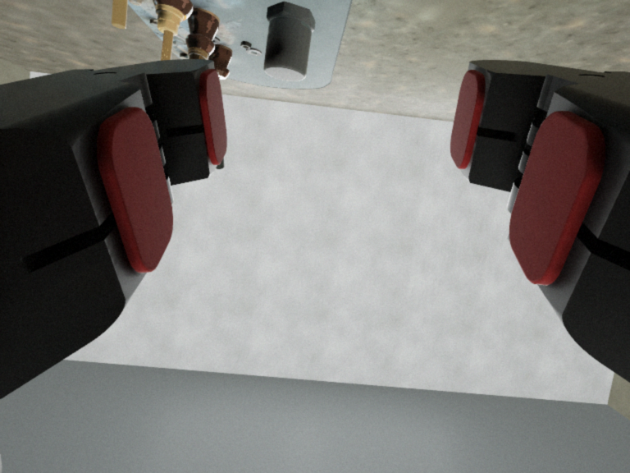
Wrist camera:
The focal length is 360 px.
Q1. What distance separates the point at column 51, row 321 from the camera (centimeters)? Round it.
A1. 6 centimeters

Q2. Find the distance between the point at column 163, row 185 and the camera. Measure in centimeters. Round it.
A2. 9 centimeters

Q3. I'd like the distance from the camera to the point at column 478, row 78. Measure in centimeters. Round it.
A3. 12 centimeters

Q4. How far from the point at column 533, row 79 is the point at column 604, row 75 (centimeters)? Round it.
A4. 2 centimeters

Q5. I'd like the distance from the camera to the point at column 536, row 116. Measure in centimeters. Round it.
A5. 11 centimeters

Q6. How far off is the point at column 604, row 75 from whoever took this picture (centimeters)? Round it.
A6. 10 centimeters

